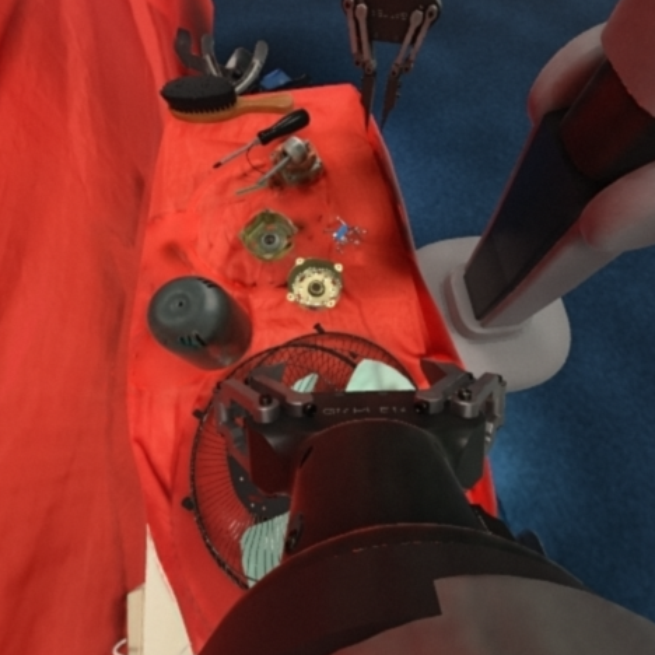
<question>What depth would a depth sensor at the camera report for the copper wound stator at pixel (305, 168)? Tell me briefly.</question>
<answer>I'd estimate 49.4 cm.</answer>
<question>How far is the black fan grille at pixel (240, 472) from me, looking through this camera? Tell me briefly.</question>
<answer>34.1 cm from the camera.</answer>
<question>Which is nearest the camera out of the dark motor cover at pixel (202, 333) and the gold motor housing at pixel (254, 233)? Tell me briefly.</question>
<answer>The dark motor cover.</answer>
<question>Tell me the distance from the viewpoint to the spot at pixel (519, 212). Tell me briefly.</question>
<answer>It's about 53.3 cm away.</answer>
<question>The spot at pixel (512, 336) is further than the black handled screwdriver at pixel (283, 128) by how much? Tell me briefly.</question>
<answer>Estimated 39.3 cm.</answer>
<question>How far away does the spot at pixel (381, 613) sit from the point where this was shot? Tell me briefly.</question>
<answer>About 3.2 cm from the camera.</answer>
